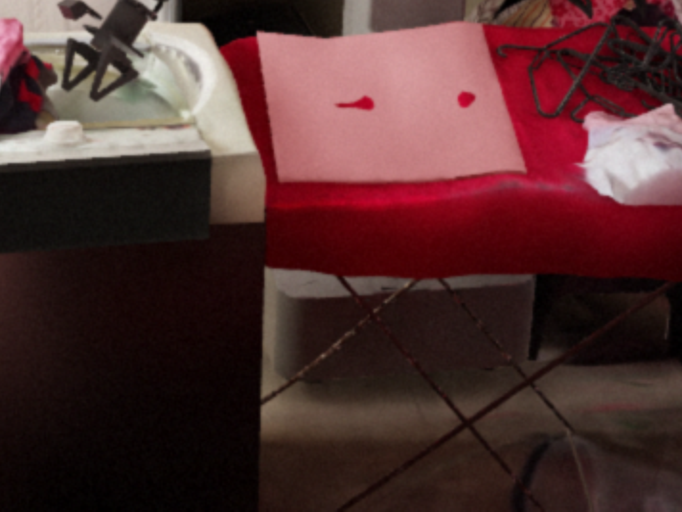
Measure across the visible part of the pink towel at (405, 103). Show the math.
Actual size ≈ 38.9 cm
Endpoints: (268, 110), (503, 99)
Apparent size = √((503 − 268)² + (110 − 99)²) = 235 px
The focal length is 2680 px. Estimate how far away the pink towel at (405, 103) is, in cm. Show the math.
Depth = focal length × actual size ÷ apparent size = 2680 × 38.9 ÷ 235 = 443.6 cm
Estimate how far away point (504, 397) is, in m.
4.420
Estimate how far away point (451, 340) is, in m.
5.082
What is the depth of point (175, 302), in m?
4.200
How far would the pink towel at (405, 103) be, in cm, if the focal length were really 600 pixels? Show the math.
Depth = focal length × actual size ÷ apparent size = 600 × 38.9 ÷ 235 = 99.3 cm
